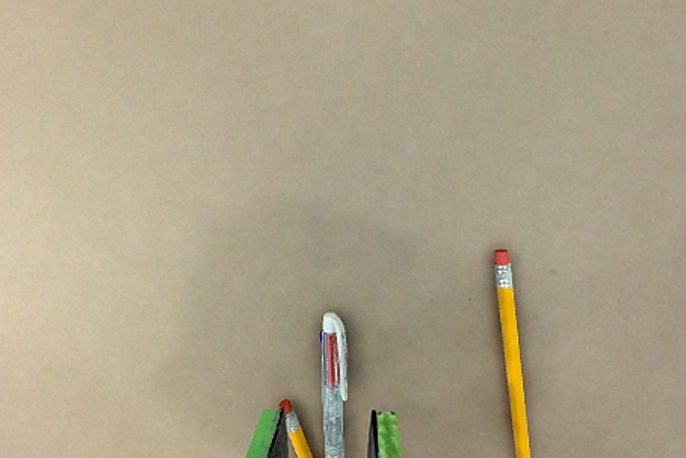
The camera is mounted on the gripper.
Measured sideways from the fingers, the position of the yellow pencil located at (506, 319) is 8.9 cm right.
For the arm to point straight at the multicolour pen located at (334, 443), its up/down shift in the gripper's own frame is 4.4 cm down.
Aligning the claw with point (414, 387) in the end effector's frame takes 4.5 cm right and 1.8 cm down.
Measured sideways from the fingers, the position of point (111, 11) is 9.4 cm left.
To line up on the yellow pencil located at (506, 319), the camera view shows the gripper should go up.
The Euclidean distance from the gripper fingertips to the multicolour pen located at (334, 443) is 5.4 cm.
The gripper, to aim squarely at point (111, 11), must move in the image up.
